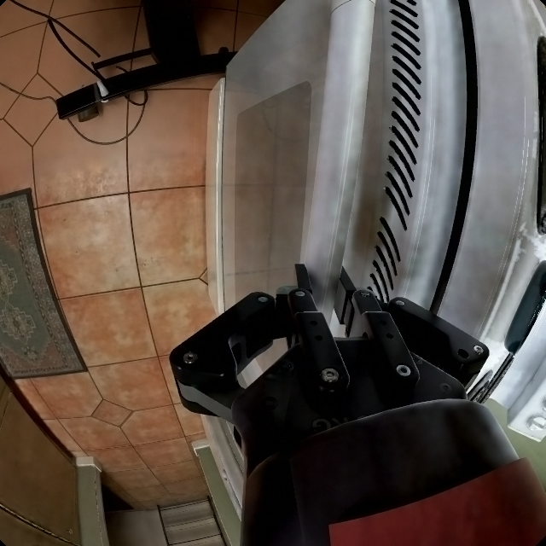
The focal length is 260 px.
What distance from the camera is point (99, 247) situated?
30.98 inches

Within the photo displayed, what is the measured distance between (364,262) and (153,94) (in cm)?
87.4

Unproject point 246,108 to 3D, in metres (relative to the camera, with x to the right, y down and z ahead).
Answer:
(-0.046, -0.280, 0.387)

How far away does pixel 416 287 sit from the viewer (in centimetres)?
16.1

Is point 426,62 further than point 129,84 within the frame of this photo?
No

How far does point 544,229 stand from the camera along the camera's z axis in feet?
0.466

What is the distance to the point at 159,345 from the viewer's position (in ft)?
3.408

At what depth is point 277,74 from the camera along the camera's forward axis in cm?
26.9

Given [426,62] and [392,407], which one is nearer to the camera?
[392,407]

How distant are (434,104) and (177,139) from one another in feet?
2.779

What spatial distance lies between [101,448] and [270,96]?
188.2 cm

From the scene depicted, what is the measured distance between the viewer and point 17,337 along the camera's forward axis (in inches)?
28.23

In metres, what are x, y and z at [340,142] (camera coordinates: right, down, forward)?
(0.034, -0.066, 0.119)

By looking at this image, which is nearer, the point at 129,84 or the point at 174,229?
the point at 129,84

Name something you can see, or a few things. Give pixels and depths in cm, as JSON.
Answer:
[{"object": "cabinet door", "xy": [45, 461], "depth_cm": 72.6}]

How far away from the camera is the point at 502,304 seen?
0.488 ft

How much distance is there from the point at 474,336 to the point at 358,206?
0.124 metres

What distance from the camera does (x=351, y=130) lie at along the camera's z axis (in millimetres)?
114
